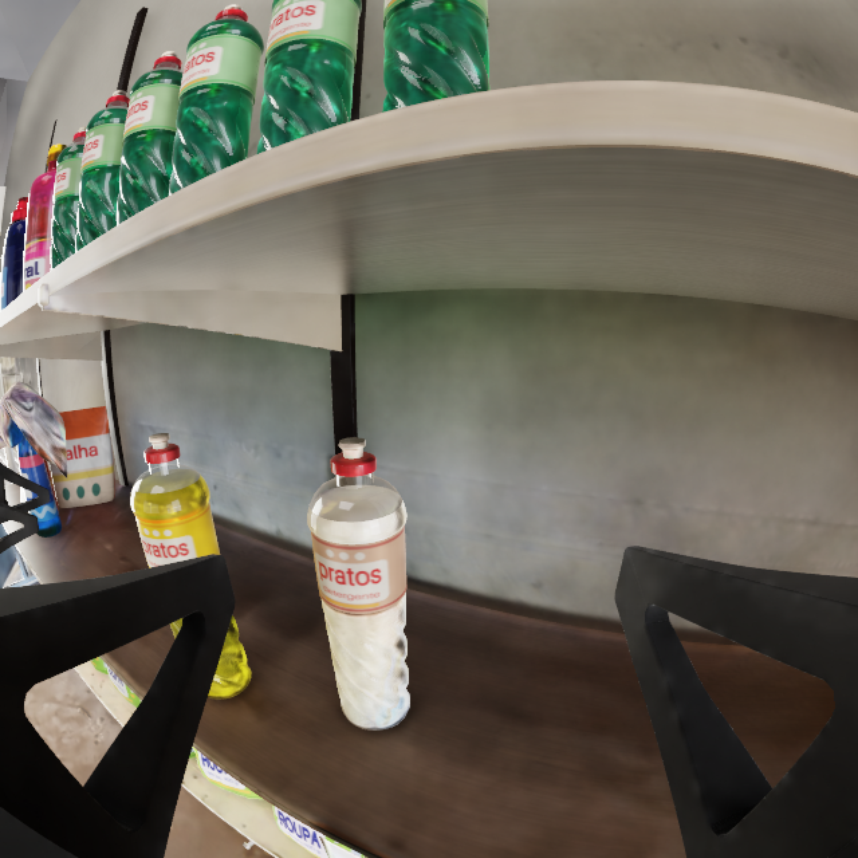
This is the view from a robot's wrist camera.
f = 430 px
EE vertical move in image to aim at the green dish soap bottle seen at (232,48) = up
shift to point the gripper at the grey shelf seen at (535,213) (inches; count right and up as positive) = 1.3, 3.4
distance, fingertips to the white dish soap bottle seen at (368,546) (inches) = 6.5
the green dish soap bottle seen at (232,48) horizontal side vs hand = left
horizontal and vertical end effector correction for the surface at (661,259) (inches; use signs: + is right and up) = 4.2, 3.4
